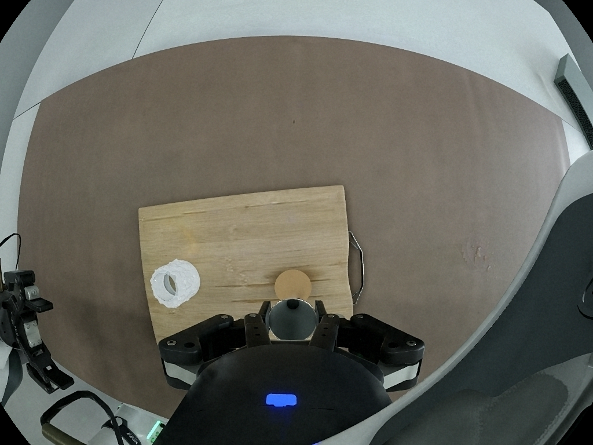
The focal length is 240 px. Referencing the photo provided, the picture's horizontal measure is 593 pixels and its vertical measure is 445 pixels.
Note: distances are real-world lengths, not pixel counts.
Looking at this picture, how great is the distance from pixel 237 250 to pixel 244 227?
0.111 feet

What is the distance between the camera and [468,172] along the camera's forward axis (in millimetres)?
334

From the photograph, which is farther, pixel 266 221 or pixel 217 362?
pixel 266 221

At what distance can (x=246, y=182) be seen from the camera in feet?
1.131

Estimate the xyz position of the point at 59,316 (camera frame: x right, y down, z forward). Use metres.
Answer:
(-0.592, 0.236, 0.353)

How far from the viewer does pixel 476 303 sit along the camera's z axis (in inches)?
12.83

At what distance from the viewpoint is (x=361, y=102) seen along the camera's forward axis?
343mm

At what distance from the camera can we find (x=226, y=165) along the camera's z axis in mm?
347

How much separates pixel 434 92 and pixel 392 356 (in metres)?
0.437

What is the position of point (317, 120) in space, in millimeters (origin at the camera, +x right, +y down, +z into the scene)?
(33, -156, 344)

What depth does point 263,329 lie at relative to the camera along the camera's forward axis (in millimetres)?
120

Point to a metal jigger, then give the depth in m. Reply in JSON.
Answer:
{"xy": [288, 285], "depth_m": 0.251}

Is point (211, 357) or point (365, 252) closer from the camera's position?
point (211, 357)

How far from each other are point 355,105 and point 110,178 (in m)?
0.461

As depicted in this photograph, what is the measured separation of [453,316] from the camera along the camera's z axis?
0.327 m

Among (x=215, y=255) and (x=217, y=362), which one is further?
(x=215, y=255)

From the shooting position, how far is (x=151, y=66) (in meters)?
0.360

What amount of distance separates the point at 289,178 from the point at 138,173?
0.269 metres
